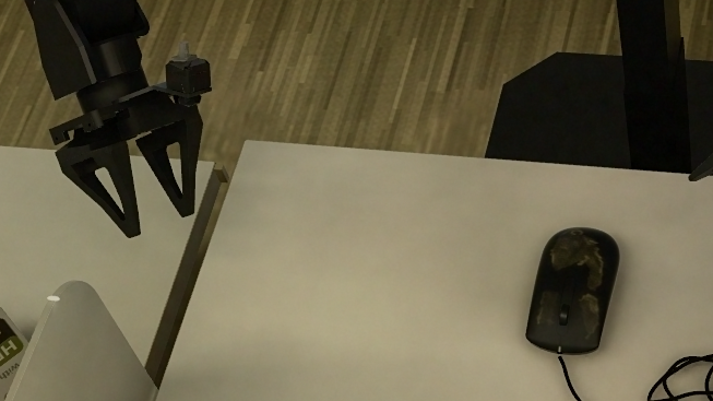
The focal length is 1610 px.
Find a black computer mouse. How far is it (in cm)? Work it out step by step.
Location: (577, 257)
Edges: (535, 281), (611, 300)
Span in pixels = √((611 − 535)² + (300 − 281)²) = 78 px
Actual span ≈ 6.0 cm
Distance from the camera = focal length × actual span / span in pixels = 1610 × 6.0 / 78 = 123.8 cm
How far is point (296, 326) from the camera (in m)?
1.306
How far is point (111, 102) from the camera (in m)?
1.247
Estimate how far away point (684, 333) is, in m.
1.224
